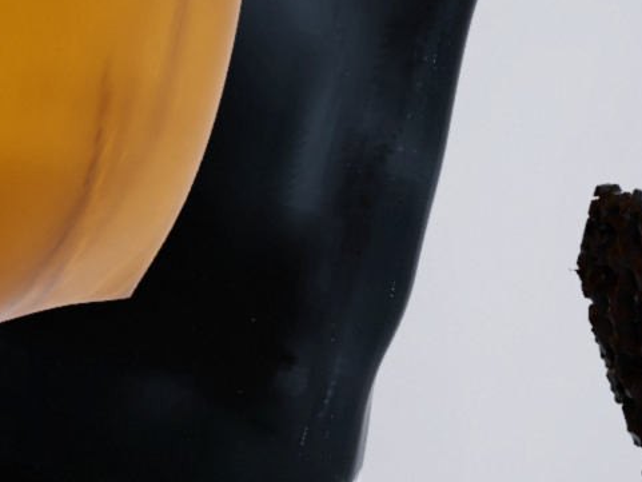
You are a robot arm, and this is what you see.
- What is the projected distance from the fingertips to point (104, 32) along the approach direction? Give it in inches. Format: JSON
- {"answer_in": 3.5}
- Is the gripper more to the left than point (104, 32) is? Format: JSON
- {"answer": false}
